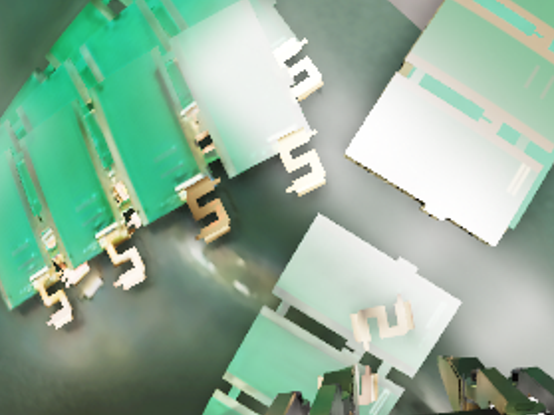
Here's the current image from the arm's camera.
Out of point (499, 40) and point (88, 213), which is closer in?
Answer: point (499, 40)
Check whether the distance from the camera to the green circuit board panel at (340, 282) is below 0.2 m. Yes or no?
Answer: no
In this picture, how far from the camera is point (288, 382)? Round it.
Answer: 0.24 m
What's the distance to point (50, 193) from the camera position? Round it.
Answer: 0.26 m
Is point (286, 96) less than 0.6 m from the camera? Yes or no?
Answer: yes
